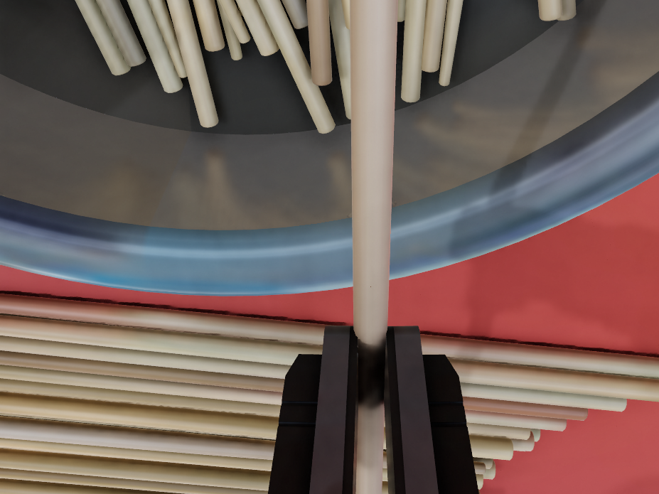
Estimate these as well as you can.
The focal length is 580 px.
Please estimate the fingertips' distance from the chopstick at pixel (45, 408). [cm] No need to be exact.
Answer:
Roughly 15 centimetres
